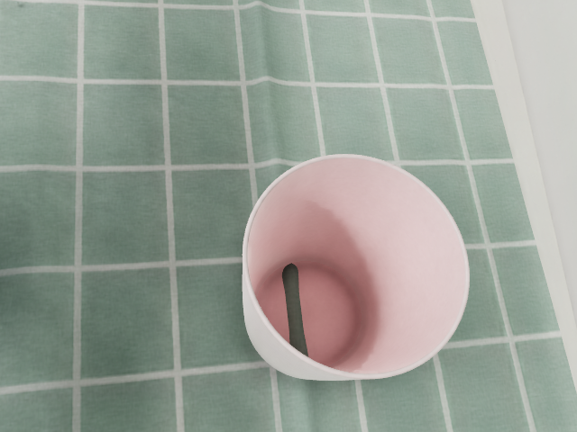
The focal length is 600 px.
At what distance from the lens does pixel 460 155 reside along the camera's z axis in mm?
318

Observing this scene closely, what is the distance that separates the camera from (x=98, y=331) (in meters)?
0.250

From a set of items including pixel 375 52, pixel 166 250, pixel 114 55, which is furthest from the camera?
pixel 375 52

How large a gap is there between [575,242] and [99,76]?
0.815 feet

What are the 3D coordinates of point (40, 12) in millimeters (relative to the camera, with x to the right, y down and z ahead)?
(-122, -101, 301)

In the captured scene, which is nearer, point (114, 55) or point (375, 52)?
point (114, 55)

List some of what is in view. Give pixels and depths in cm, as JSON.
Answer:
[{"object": "pink cup", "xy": [378, 266], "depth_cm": 25.3}]

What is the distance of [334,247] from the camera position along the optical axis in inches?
10.35

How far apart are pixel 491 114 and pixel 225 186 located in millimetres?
156

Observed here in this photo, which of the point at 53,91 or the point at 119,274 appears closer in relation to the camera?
the point at 119,274

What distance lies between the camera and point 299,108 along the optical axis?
1.012 ft

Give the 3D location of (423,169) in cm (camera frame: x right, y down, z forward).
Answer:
(7.0, -2.4, 31.0)

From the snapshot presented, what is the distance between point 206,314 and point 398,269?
0.084 m

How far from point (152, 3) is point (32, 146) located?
0.333 ft

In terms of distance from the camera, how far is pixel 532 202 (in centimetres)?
31.4

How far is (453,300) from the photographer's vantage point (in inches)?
7.88

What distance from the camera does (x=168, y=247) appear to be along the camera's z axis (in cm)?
26.8

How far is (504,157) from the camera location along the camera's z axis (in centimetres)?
32.2
